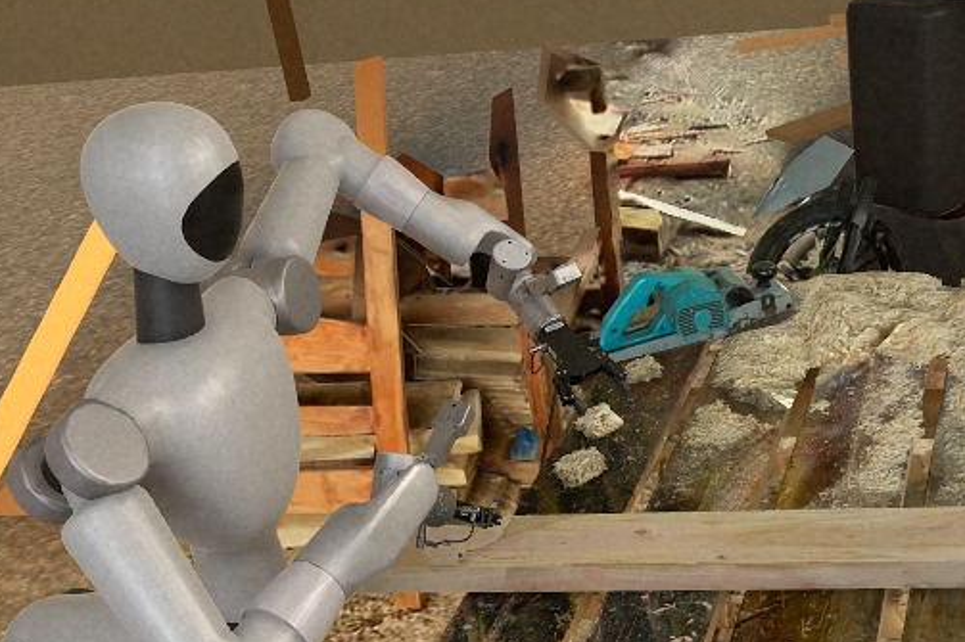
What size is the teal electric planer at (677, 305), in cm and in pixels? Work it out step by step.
True size ≈ 34.6 cm
Opposite edges: (602, 321), (782, 285)
Size in pixels = √((782 − 602)² + (321 − 285)²) = 184 px
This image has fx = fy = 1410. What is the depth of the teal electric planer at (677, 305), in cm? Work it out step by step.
Depth = focal length × true size / size in pixels = 1410 × 34.6 / 184 = 265.1 cm
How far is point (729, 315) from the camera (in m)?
2.593
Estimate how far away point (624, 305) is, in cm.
257.3
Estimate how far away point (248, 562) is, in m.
1.787
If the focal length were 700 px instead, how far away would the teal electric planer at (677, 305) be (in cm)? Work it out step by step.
Depth = focal length × true size / size in pixels = 700 × 34.6 / 184 = 131.6 cm
